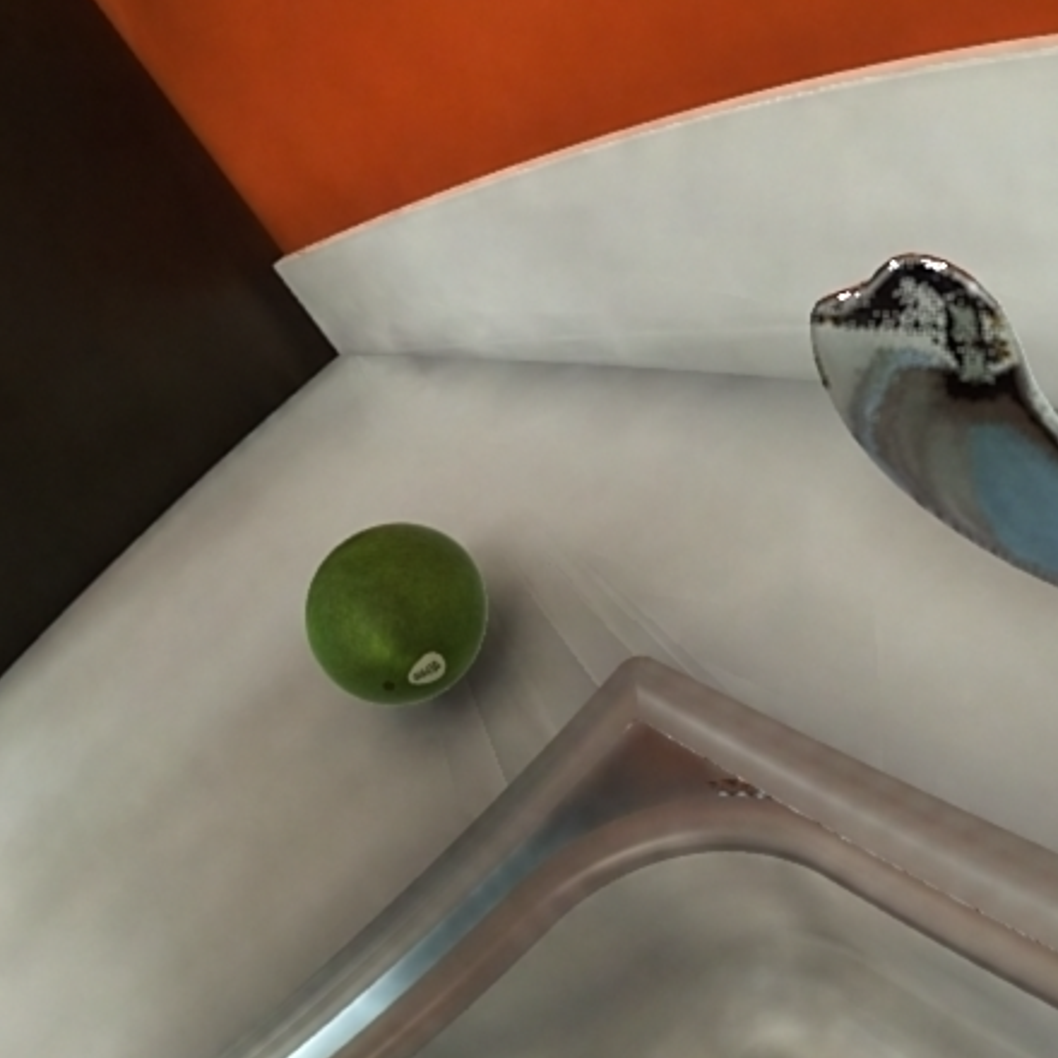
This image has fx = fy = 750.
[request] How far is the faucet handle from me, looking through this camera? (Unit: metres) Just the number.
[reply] 0.081
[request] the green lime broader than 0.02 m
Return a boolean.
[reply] true
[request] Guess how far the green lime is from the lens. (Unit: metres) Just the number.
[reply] 0.213
